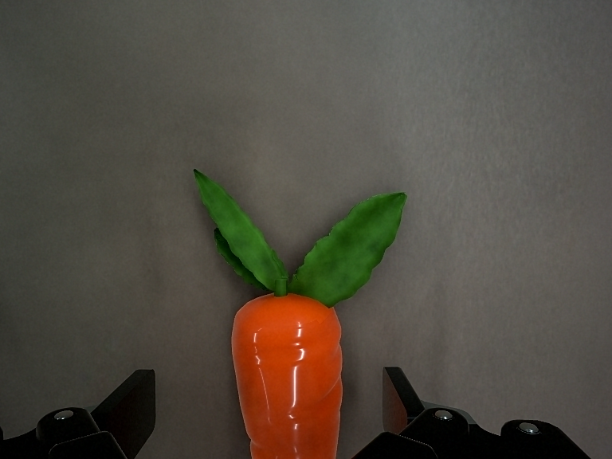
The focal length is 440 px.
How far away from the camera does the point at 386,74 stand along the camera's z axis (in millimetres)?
190

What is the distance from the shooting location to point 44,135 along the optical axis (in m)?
0.193

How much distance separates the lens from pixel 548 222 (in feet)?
0.631

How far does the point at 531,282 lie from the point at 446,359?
50mm

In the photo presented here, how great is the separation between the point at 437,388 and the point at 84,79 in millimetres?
206

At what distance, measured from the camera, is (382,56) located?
0.622 ft

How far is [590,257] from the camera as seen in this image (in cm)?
19.3

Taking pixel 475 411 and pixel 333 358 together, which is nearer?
pixel 333 358

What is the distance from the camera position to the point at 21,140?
19.3cm

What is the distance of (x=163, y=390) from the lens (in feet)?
0.648

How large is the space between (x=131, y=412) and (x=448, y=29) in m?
0.189

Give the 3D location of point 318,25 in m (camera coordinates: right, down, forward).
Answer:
(0.005, -0.088, 0.189)

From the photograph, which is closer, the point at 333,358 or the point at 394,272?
the point at 333,358

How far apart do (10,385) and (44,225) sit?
0.074 metres

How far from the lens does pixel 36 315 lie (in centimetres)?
19.7

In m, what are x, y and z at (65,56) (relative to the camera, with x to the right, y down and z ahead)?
(-0.104, -0.075, 0.191)
